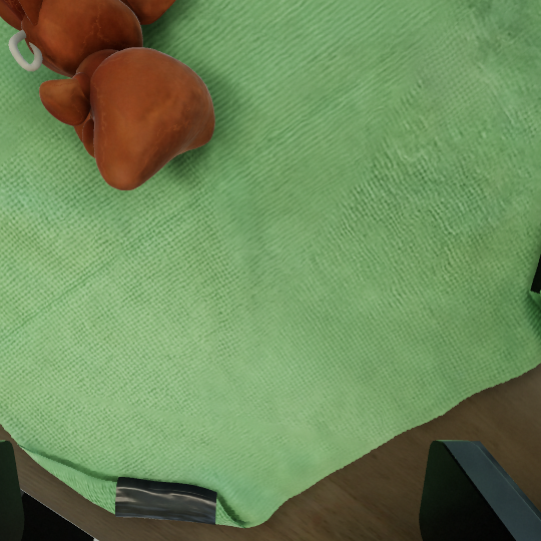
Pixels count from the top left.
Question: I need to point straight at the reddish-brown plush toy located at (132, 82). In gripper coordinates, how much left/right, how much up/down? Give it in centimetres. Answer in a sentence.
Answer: To center the reddish-brown plush toy located at (132, 82) on the tool axis, the gripper moves 2.7 cm left and 7.7 cm up.

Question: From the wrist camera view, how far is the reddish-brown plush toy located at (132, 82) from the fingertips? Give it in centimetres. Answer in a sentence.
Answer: Measured from the fingertips, the reddish-brown plush toy located at (132, 82) is 10.3 cm away.

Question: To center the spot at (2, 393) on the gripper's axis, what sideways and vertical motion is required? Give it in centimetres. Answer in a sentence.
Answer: The alignment correction needed for the spot at (2, 393) in the gripper frame is 10.4 cm left and 5.4 cm down.

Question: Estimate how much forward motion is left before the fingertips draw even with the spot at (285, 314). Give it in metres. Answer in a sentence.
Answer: The approach depth from the fingertips to the spot at (285, 314) is about 0.104 m.

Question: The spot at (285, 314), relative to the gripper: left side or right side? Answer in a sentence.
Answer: The lateral correction needed for the spot at (285, 314) is to the right.

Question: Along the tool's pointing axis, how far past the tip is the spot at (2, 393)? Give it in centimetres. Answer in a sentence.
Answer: Measured along the approach axis, the fingertips are short of the spot at (2, 393) by 10.3 cm.

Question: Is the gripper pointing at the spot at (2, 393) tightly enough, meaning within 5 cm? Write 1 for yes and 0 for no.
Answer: 0

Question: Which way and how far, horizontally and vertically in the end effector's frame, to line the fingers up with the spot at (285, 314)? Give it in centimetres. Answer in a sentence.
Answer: To center the spot at (285, 314) on the tool axis, the gripper moves 2.8 cm right and 1.4 cm down.

